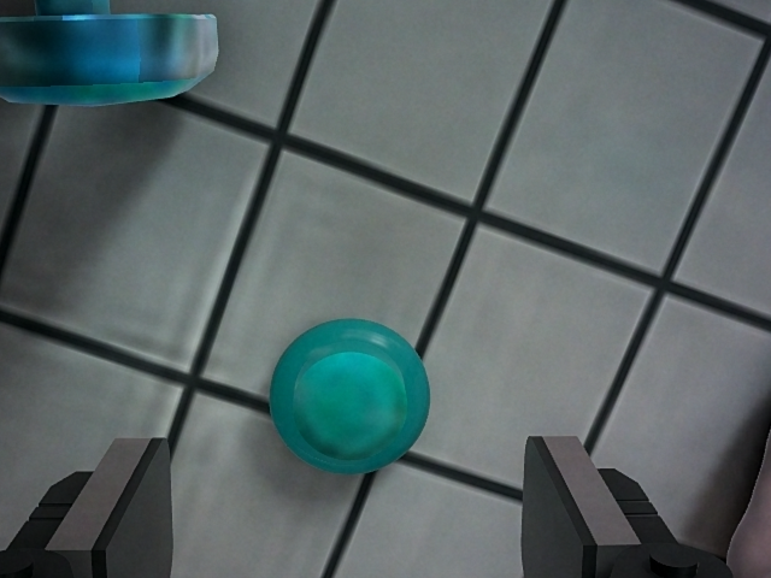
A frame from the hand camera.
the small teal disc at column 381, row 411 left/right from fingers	Right by 0.006 m
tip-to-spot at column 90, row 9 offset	Left by 0.035 m, up by 0.069 m, forward by 0.013 m
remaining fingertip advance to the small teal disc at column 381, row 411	0.038 m
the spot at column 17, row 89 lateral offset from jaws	Left by 0.043 m
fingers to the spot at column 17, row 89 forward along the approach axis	0.006 m
